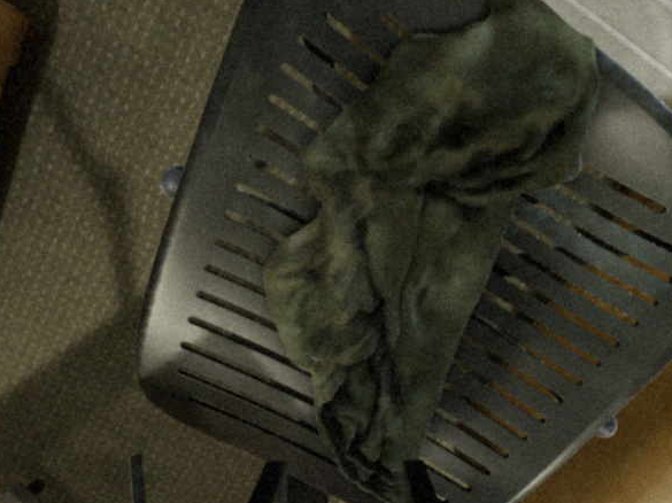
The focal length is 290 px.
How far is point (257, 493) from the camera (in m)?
0.084
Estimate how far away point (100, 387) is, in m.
0.810
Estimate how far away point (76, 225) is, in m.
0.727
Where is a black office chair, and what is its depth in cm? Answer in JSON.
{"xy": [648, 134], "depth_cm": 24.9}
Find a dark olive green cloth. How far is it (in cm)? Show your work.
Location: (494, 109)
Edges: (305, 167), (492, 264)
Apparent size = sqrt((492 - 305)^2 + (264 - 167)^2) = 211 px
Physical size: about 18.1 cm
Depth = focal length * physical size / apparent size = 290 * 18.1 / 211 = 24.9 cm
